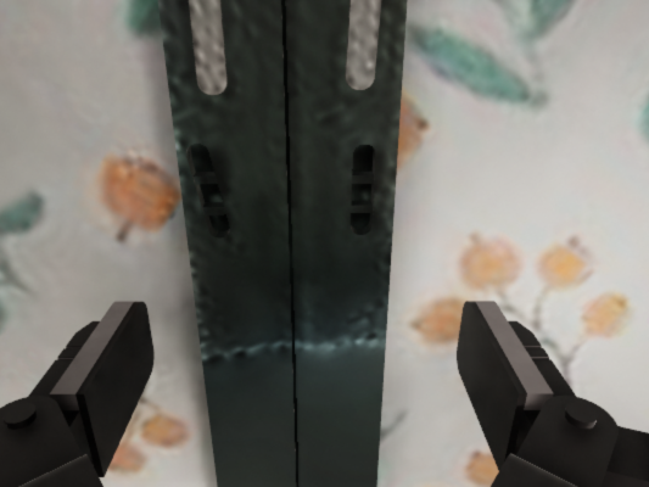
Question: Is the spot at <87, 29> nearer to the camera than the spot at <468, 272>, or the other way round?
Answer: the spot at <87, 29>

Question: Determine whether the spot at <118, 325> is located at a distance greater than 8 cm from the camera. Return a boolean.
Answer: true

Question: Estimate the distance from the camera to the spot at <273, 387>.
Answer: 17.4 cm

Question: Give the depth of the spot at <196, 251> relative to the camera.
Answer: 15.1 cm

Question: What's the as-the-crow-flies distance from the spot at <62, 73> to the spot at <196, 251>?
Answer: 6.3 cm

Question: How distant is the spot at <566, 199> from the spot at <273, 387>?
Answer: 11.7 cm

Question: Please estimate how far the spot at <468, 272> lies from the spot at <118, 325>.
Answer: 11.5 cm

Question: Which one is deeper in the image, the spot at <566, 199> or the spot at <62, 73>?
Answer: the spot at <566, 199>

